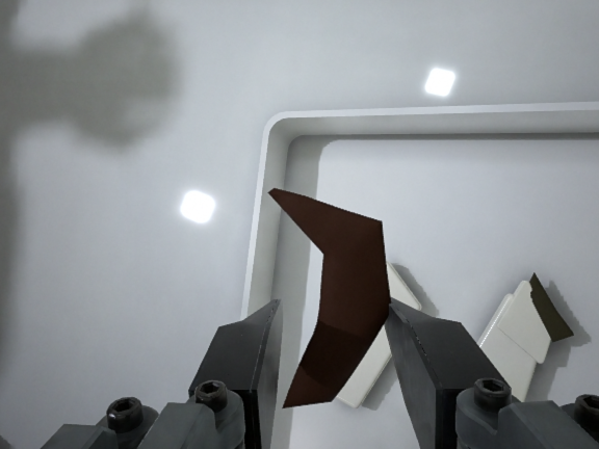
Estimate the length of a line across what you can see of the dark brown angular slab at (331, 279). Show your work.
Real size: about 5.6 cm
Edges: (326, 202), (339, 391)
Size in the image = sqrt((339 - 326)^2 + (391 - 202)^2) = 189 px
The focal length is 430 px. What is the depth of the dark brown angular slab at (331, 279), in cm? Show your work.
Distance = focal length * real size / size in the image = 430 * 5.6 / 189 = 12.7 cm
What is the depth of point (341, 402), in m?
0.30
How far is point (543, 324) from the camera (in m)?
0.24
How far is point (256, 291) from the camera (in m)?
0.30
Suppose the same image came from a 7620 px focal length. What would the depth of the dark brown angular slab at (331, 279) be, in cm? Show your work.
Distance = focal length * real size / size in the image = 7620 * 5.6 / 189 = 225.8 cm
